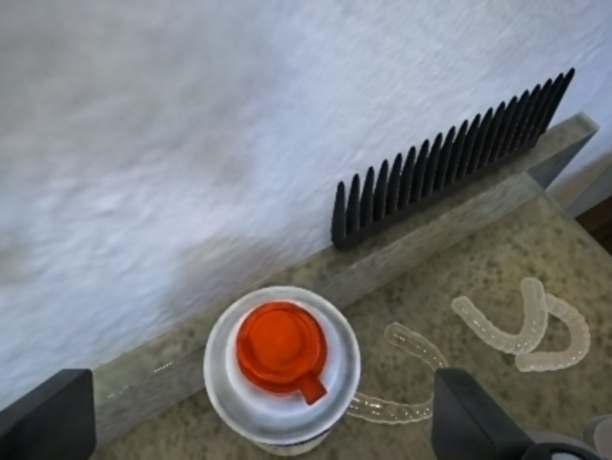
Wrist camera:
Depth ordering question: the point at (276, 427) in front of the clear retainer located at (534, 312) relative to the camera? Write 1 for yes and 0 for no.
1
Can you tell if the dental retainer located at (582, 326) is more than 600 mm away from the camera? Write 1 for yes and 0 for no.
0
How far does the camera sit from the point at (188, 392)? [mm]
~277 mm
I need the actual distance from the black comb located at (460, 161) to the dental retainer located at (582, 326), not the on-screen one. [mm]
~156 mm
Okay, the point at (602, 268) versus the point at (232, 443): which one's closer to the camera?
the point at (232, 443)
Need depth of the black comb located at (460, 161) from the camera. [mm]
~249 mm
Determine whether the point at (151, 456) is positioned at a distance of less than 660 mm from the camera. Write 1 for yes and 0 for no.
1
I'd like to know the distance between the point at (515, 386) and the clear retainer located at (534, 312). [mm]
~53 mm
